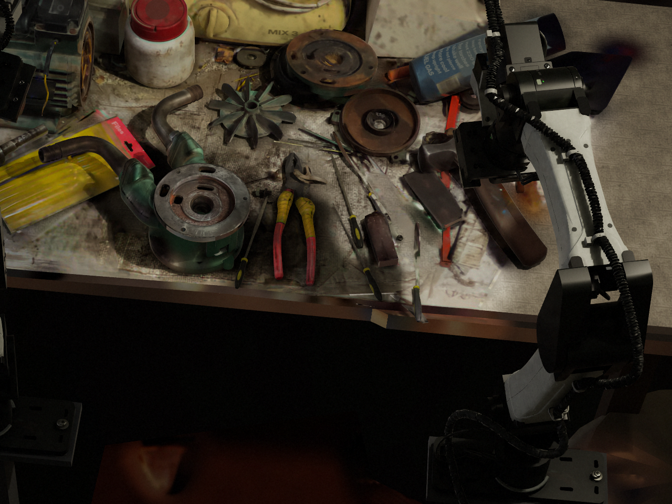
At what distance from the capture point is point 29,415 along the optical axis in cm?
211.0

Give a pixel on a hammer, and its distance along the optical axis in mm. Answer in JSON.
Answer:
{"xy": [516, 237], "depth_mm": 2308}

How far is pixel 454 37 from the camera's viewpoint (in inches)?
98.33

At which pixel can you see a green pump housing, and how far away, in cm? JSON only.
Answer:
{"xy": [179, 215], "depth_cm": 224.2}

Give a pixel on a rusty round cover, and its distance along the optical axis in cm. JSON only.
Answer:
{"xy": [380, 144], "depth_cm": 242.1}

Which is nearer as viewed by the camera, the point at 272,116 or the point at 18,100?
the point at 18,100

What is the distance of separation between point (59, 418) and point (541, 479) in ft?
1.834

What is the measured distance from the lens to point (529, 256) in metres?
2.295

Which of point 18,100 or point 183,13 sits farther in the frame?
point 183,13

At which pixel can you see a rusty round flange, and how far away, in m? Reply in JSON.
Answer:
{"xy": [328, 55], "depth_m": 2.458}

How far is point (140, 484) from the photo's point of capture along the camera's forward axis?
243.4cm

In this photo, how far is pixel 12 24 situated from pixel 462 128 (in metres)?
0.507

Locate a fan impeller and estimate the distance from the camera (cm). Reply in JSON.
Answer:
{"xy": [266, 118], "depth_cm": 241.2}

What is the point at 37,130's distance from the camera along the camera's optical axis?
2.365 m

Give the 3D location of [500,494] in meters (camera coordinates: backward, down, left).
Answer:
(-2.094, 0.278, -0.188)

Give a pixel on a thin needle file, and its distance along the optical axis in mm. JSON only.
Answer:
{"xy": [376, 291], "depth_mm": 2267}

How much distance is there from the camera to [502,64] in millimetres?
1927

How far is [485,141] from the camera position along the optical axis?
1.994m

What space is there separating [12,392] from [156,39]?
0.573 m

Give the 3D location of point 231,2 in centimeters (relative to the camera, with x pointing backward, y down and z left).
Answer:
(-246.6, -33.7, 14.1)

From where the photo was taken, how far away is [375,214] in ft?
7.659

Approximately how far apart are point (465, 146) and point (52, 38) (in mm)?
605

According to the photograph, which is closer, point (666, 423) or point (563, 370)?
point (563, 370)
